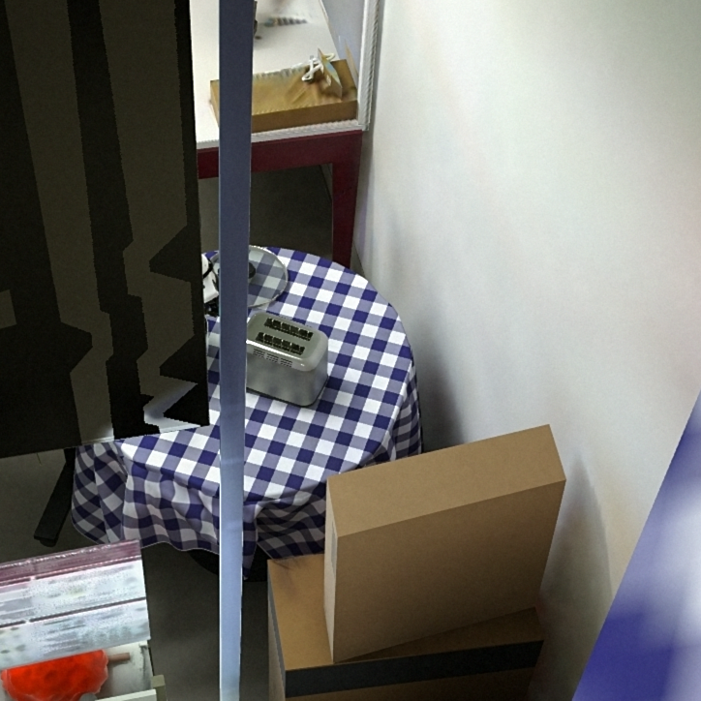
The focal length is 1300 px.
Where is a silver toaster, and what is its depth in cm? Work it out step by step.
Position in the image: (290, 346)
Edge pixels: (271, 398), (297, 322)
Size in pixels = sqrt((297 - 271)^2 + (398 - 322)^2) = 80 px
Actual size ≈ 22.6 cm
Distance = focal length * actual size / size in pixels = 1300 * 22.6 / 80 = 367.3 cm
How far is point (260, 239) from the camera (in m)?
5.062
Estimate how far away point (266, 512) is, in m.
3.452
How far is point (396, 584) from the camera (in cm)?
286.8
